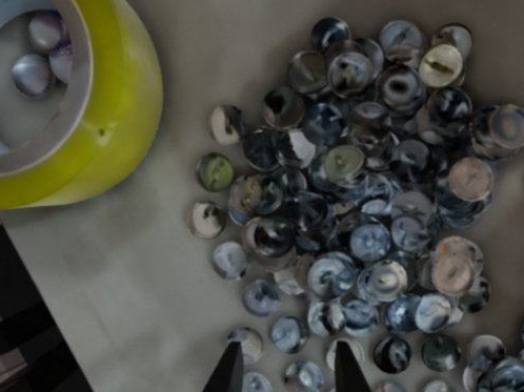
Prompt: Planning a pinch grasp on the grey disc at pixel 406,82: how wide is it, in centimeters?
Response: 2.0 cm

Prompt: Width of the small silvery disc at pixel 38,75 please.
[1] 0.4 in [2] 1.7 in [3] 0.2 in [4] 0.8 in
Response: 4

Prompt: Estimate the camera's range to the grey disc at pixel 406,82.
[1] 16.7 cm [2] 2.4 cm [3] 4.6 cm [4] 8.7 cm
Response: 1

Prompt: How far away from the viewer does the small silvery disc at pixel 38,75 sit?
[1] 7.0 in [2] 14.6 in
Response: 1

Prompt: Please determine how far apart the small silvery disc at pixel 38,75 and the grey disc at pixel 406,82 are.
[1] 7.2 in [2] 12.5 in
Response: 1

